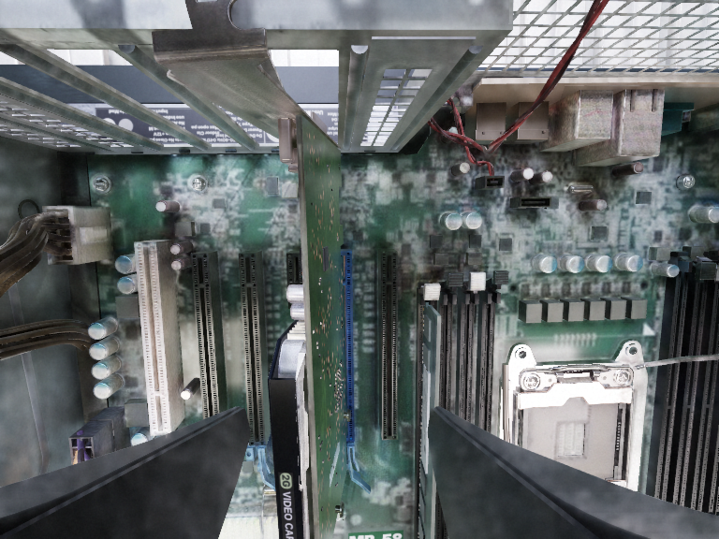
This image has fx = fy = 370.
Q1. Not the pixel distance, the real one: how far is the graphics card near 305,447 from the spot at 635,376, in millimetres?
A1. Roughly 173 mm in a straight line.

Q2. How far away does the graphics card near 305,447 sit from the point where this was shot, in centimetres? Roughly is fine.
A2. The graphics card near 305,447 sits about 11 cm away.

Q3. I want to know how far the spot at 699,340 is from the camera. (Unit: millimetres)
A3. Roughly 185 mm.

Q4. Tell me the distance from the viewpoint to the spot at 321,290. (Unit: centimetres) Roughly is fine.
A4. It's about 12 cm away.

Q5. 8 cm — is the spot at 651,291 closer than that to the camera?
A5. no

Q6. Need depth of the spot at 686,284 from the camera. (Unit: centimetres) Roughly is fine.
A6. Its depth is about 18 cm.

